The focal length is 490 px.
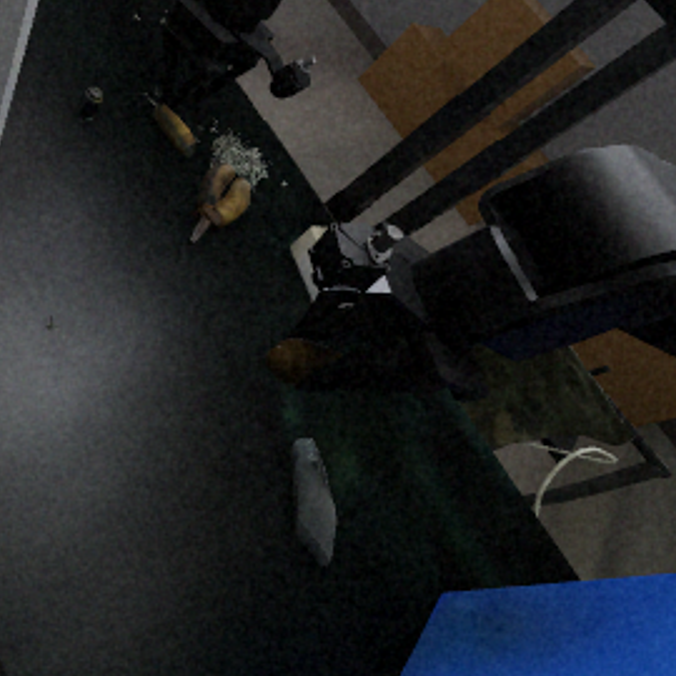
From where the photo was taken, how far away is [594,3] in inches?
30.58

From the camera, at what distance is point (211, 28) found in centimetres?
42.0

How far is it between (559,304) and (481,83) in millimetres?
700

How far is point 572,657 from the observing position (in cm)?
42.0

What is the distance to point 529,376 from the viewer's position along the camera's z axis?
1271mm

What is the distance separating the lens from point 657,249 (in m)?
0.26

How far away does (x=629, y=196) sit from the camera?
268 mm

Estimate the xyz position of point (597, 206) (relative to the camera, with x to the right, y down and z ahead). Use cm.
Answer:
(9.6, -6.1, 26.9)

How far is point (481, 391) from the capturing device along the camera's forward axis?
32.6cm

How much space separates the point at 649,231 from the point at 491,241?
54 millimetres

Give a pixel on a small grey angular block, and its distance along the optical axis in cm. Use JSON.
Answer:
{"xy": [319, 527], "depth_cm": 43.9}

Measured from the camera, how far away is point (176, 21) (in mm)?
425

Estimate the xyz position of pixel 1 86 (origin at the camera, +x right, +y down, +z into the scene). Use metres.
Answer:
(-0.079, -0.060, 0.091)

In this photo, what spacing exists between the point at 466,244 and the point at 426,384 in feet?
0.24

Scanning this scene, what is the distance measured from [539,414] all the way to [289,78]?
100.2 cm
